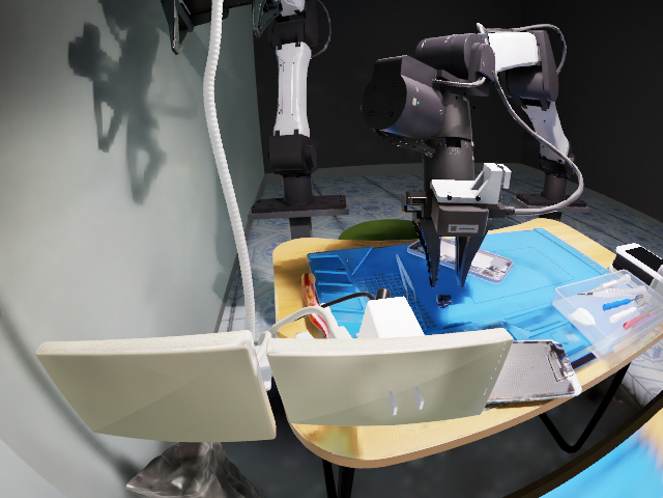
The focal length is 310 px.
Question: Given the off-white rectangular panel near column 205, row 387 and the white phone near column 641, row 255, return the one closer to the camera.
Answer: The off-white rectangular panel

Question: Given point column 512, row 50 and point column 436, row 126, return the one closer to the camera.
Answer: Point column 436, row 126

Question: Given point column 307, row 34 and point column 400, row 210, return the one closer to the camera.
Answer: Point column 307, row 34

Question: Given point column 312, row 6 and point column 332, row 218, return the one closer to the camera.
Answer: Point column 312, row 6

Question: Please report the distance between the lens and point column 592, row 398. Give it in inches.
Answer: 22.0in

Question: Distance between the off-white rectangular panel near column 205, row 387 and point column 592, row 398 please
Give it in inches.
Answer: 36.9in

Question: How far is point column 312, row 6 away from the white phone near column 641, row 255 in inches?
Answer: 29.2in

